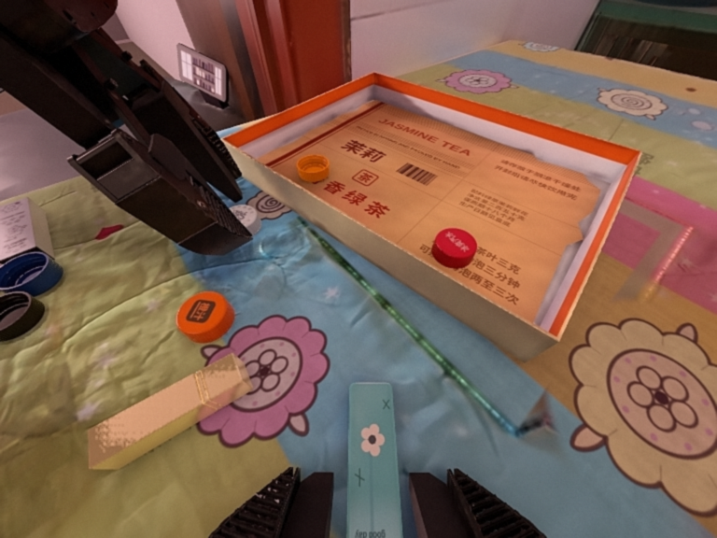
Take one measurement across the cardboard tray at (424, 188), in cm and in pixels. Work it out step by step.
True span ≈ 31.5 cm
Edge pixels: (271, 115), (595, 262)
Apparent span = √((595 - 271)² + (262 - 115)²) = 356 px
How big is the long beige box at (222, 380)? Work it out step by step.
True span ≈ 2.4 cm
Edge pixels: (213, 362), (233, 400)
Apparent span = √((233 - 213)² + (400 - 362)²) = 43 px
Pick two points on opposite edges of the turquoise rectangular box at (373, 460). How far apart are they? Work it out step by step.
True span ≈ 2.2 cm
Edge pixels: (348, 460), (397, 460)
Apparent span = 397 - 348 = 49 px
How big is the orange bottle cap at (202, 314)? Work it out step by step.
True span ≈ 3.2 cm
Edge pixels: (187, 299), (223, 335)
Apparent span = √((223 - 187)² + (335 - 299)²) = 51 px
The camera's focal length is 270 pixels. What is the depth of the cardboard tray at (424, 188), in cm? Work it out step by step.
Depth = focal length · true span / apparent span = 270 · 31.5 / 356 = 23.9 cm
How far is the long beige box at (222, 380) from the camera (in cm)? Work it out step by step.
Depth = focal length · true span / apparent span = 270 · 2.4 / 43 = 15.1 cm
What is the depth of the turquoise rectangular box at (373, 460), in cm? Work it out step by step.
Depth = focal length · true span / apparent span = 270 · 2.2 / 49 = 12.1 cm
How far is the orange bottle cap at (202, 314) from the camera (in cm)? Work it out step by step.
Depth = focal length · true span / apparent span = 270 · 3.2 / 51 = 16.9 cm
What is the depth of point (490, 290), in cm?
18.4
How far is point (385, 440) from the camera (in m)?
0.126
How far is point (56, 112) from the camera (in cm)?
10.6
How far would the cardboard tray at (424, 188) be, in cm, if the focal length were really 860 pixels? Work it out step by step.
Depth = focal length · true span / apparent span = 860 · 31.5 / 356 = 76.1 cm
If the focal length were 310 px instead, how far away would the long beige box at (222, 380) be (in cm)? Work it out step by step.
Depth = focal length · true span / apparent span = 310 · 2.4 / 43 = 17.3 cm
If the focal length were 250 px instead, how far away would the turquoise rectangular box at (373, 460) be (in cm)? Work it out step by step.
Depth = focal length · true span / apparent span = 250 · 2.2 / 49 = 11.2 cm
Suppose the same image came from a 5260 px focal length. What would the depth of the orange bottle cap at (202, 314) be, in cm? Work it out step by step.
Depth = focal length · true span / apparent span = 5260 · 3.2 / 51 = 330.0 cm
